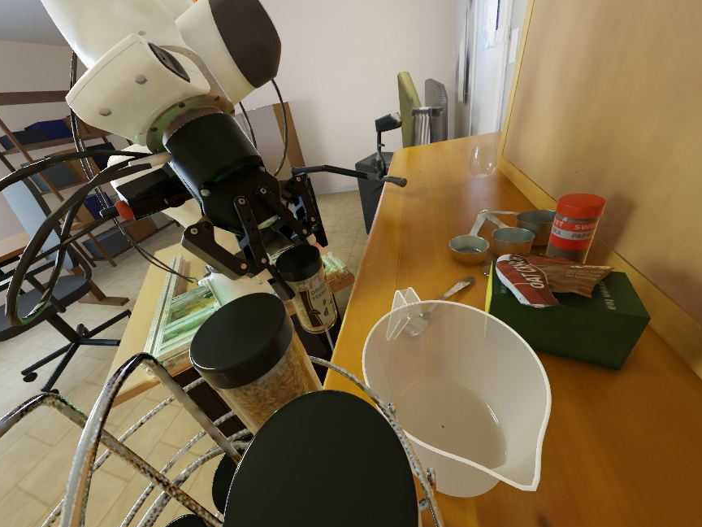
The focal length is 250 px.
What is the depth value of the metal measuring cups seen at (462, 246)?
About 52.5 cm.
How far does the camera sit from the spot at pixel (374, 164)?
About 75.7 cm.
Is the spot at pixel (685, 18) more remote from the camera than the clear glass seen at (482, 157)?
Nope.
